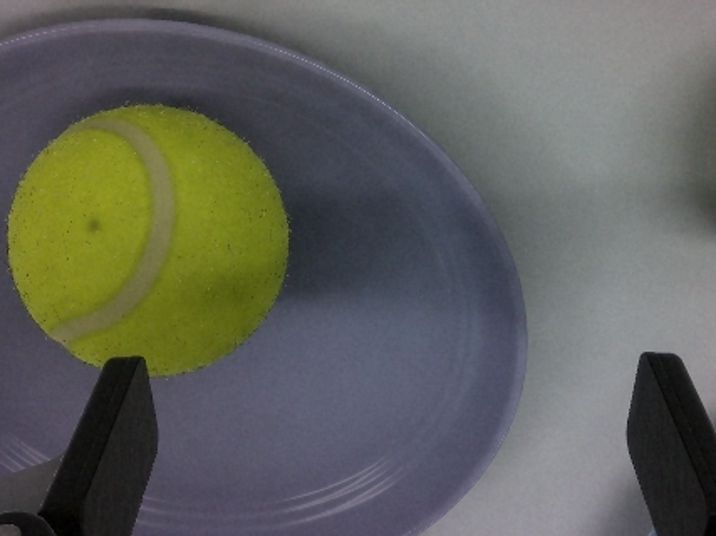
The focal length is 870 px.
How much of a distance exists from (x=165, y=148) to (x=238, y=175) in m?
0.018

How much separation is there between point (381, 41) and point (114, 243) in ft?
0.303

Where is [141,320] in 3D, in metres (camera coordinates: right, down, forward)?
(-0.047, 0.011, 0.192)

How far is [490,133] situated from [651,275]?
2.79 inches

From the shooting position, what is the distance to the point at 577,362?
28.7cm

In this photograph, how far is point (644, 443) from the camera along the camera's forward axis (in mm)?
148

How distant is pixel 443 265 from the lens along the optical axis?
0.843 ft

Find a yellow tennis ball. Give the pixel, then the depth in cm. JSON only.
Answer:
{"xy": [131, 228], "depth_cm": 18.6}

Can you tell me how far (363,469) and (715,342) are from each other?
125 millimetres

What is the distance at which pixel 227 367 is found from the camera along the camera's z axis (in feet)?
0.930

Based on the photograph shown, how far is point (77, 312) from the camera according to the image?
0.631 ft

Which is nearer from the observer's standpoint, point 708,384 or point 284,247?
point 284,247

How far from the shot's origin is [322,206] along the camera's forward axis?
252 mm

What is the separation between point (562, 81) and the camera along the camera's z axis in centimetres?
23.7

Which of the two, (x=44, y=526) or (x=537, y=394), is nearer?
(x=44, y=526)

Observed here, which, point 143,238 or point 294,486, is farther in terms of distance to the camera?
point 294,486

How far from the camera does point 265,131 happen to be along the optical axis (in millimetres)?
239

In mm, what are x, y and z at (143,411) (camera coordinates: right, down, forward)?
(-37, 25, 152)
